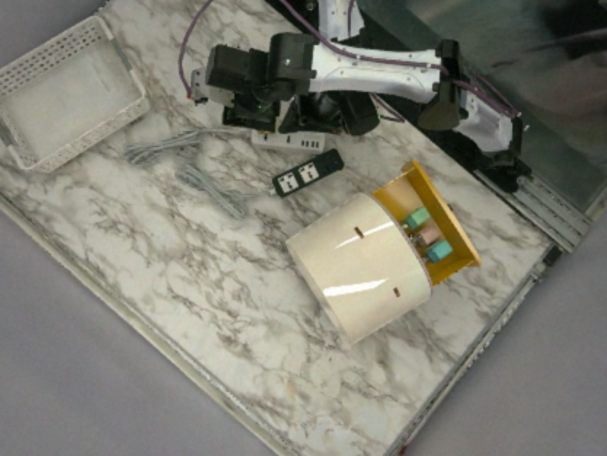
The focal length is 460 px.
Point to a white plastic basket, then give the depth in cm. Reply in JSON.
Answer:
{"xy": [66, 99], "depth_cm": 98.7}

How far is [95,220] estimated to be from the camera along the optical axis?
0.972 meters

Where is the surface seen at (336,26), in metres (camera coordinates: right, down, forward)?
(0.051, -0.309, 0.703)

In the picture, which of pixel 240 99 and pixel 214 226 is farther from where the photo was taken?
pixel 214 226

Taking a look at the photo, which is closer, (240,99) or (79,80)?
(240,99)

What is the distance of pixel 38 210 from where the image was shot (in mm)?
965

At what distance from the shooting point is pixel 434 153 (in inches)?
40.83

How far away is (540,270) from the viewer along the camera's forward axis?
41.14 inches

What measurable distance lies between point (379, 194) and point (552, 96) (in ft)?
1.636

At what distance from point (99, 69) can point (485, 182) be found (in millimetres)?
901

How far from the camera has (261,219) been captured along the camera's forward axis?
997 millimetres

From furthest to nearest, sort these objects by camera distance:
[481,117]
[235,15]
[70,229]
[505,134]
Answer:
1. [235,15]
2. [70,229]
3. [505,134]
4. [481,117]

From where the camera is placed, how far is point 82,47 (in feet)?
3.287

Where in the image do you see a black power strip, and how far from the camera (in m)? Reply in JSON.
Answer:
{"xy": [325, 166], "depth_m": 0.985}

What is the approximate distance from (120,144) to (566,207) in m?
1.012

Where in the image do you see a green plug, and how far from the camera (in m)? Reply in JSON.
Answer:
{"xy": [411, 222], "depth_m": 0.878}

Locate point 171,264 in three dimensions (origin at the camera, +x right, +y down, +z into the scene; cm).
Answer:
(-28.7, 7.9, 97.5)

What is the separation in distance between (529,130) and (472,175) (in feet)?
0.537

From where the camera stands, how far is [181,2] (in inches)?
40.41

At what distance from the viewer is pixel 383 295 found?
0.757 metres

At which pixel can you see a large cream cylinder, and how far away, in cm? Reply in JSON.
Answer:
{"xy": [347, 241], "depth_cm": 76.2}

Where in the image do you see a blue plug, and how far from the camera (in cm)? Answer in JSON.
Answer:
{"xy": [443, 245], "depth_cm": 87.9}
